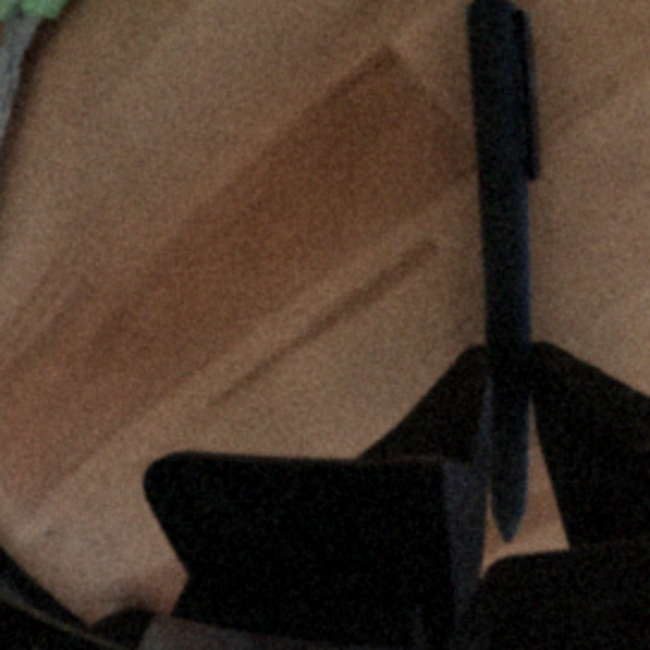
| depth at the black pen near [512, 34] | 70 millimeters |
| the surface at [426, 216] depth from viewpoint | 116 millimeters |
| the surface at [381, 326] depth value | 131 millimeters |
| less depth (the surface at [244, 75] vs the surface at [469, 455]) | The surface at [469, 455] |
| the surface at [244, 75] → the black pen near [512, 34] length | 69 millimeters |
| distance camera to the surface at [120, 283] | 148 millimeters |
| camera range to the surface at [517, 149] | 78 millimeters |
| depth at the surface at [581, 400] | 67 millimeters |
